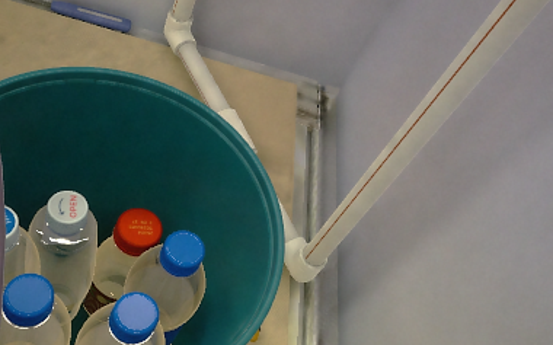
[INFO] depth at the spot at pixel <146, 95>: 502mm.
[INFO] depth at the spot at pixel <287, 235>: 764mm.
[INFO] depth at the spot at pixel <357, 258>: 775mm.
